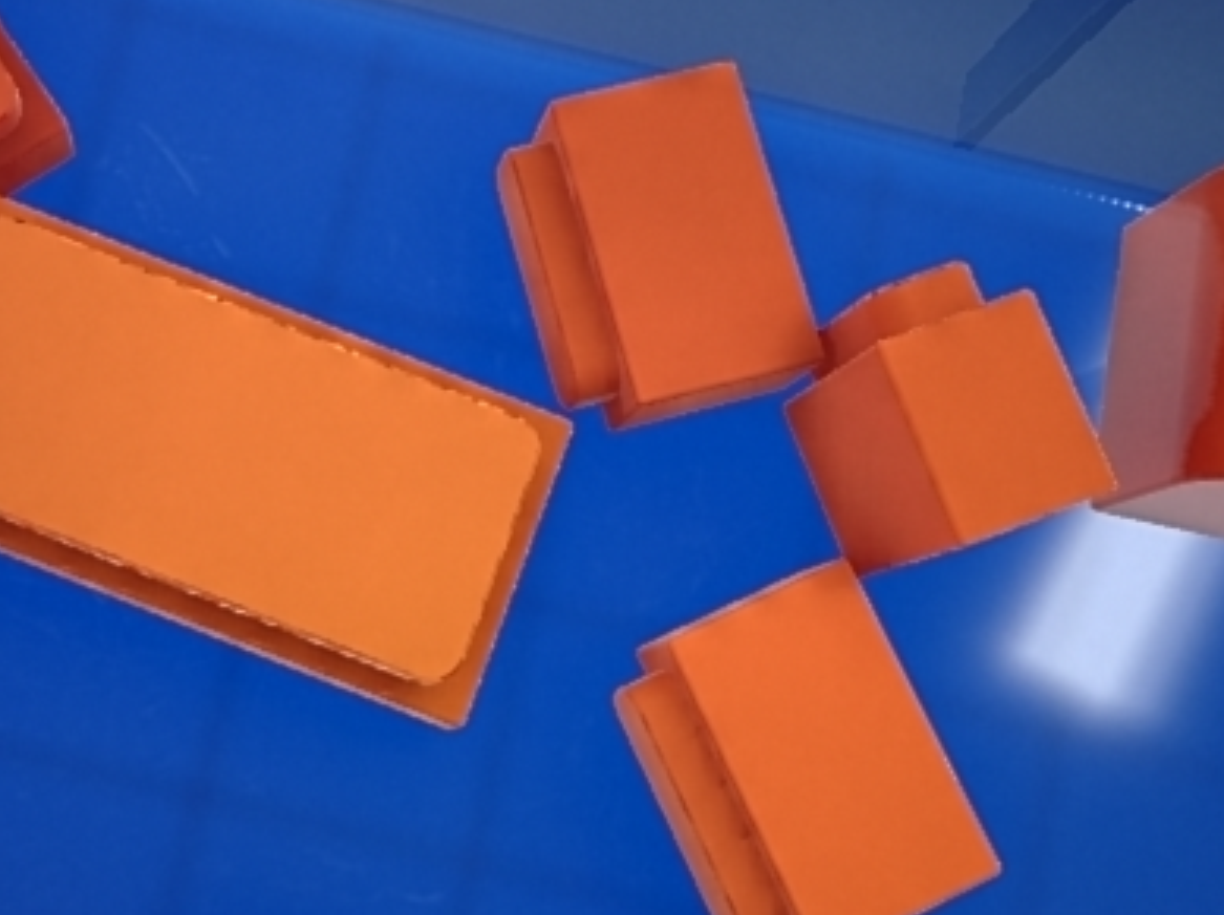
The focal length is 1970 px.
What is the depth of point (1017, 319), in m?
0.174
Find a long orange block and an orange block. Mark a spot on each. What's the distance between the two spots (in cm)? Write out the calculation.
Long orange block: at (275, 507), depth: about 18.3 cm
Orange block: at (744, 753), depth: about 17.9 cm
Difference in the image plane: about 4.8 cm
Depth difference = 18.3 - 17.9 = 0.4 cm
Total distance = sqrt(difference in the image plane^2 + depth difference^2) = sqrt(4.8^2 + 0.4^2) = 4.8 cm
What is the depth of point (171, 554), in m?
0.181
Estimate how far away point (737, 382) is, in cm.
18.8
